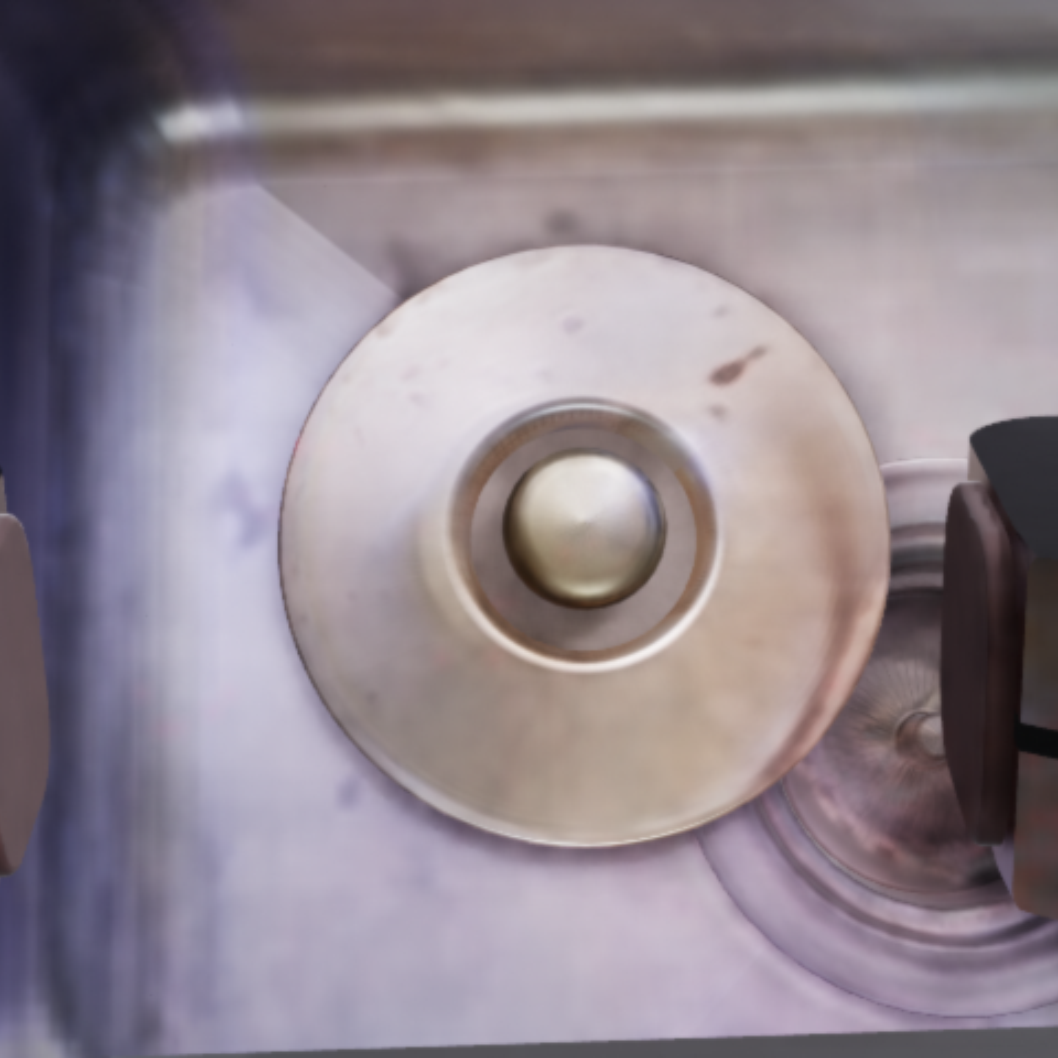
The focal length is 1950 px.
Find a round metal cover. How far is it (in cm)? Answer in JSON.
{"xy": [638, 616], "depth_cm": 39.6}
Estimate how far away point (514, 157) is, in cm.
41.4
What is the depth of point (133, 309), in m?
0.409
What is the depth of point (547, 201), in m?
0.413
